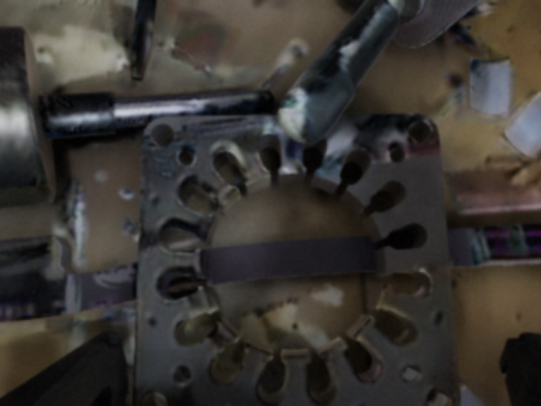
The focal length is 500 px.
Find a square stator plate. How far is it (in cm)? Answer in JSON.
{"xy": [379, 151], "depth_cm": 12.5}
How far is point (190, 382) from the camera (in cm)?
11.4
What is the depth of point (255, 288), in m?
0.14
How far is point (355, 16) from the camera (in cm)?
12.5
